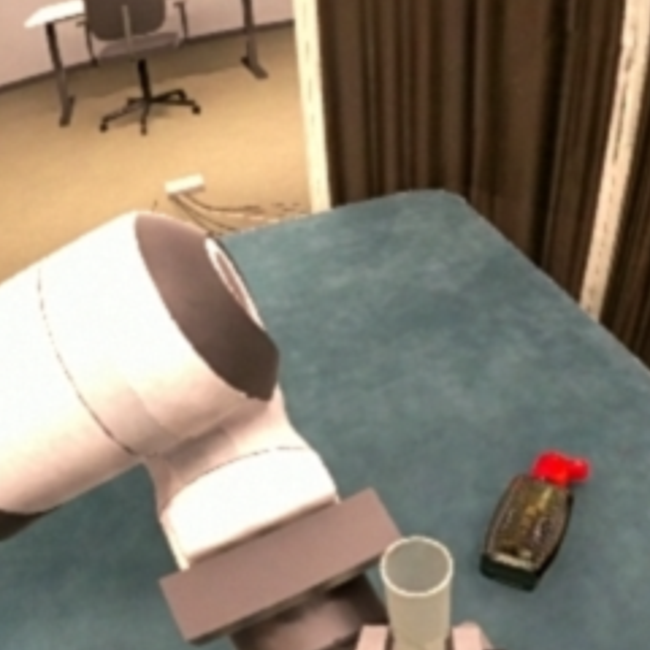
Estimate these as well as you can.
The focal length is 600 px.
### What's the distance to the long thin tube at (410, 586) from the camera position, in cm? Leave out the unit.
10.7

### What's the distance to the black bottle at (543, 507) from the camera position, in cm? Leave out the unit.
37.5

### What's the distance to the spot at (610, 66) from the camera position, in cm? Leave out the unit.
78.9

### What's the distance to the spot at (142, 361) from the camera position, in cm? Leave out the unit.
21.1

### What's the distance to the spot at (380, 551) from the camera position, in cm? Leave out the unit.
21.5

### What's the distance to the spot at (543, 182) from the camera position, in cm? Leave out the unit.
89.2

